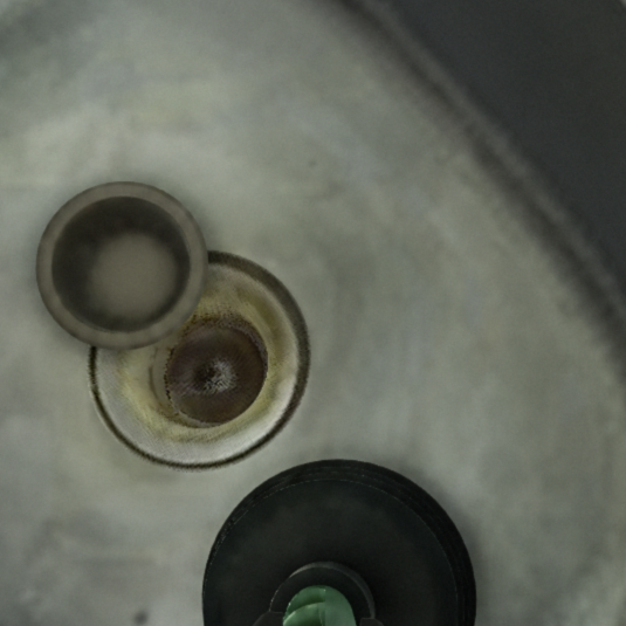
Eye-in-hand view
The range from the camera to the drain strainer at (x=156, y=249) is 306mm.
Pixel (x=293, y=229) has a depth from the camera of 302mm.
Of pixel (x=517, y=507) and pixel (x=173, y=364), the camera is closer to pixel (x=517, y=507).
